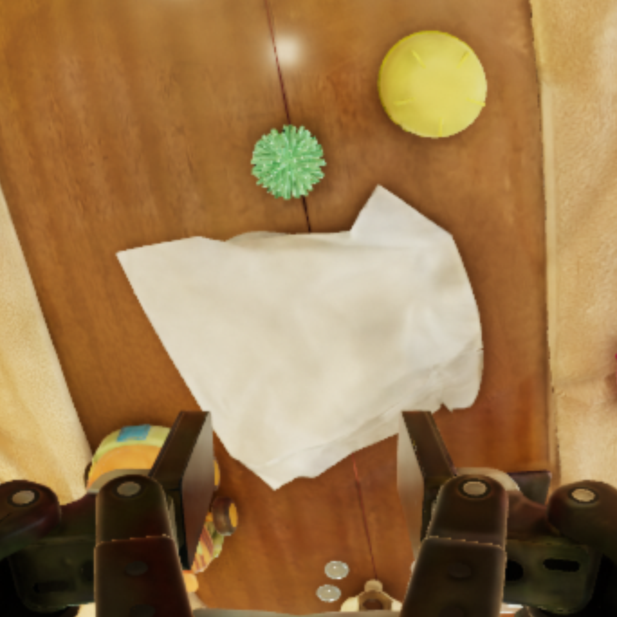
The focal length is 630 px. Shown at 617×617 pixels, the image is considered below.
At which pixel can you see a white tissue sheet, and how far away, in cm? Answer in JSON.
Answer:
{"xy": [332, 325], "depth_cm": 37.9}

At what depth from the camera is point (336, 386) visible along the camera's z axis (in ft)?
1.303

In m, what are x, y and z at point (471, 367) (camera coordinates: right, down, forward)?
(0.104, 0.038, 0.390)

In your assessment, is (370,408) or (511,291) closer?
(511,291)

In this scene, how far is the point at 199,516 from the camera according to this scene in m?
0.130

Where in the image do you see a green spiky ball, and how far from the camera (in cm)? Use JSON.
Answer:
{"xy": [282, 161], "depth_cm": 31.1}

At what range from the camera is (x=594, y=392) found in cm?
38.1

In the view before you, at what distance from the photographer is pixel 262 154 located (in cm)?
31.6

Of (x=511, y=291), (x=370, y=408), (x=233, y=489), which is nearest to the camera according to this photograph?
(x=511, y=291)

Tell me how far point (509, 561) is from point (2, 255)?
0.368 m

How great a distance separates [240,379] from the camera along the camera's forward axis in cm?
40.4

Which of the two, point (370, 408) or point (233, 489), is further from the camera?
point (233, 489)

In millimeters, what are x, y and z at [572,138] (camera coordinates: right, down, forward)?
(150, -94, 322)

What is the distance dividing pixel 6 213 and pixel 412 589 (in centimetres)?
36.9

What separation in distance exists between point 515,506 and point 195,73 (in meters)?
0.293

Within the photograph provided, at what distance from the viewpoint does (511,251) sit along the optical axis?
0.362 m

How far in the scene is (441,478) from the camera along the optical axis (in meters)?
0.113

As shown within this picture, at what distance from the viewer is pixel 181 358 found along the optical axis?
1.317 feet

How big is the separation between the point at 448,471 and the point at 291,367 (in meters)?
0.282
